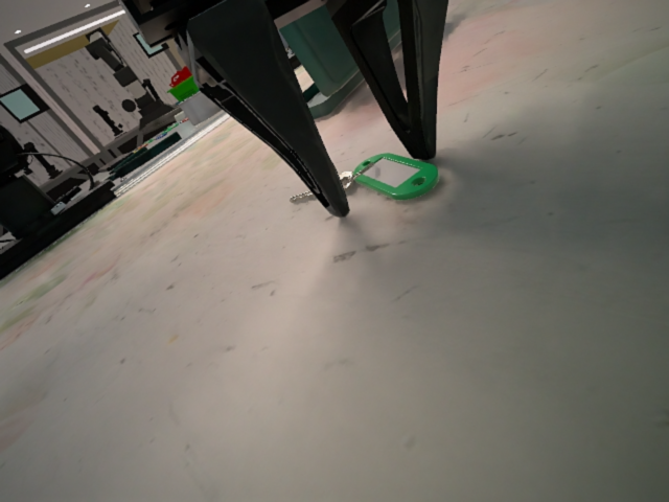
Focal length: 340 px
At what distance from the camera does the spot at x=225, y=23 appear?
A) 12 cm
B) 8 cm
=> B
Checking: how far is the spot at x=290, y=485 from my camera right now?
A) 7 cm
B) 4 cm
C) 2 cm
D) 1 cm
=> A
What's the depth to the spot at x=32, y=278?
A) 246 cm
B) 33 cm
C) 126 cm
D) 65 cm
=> B
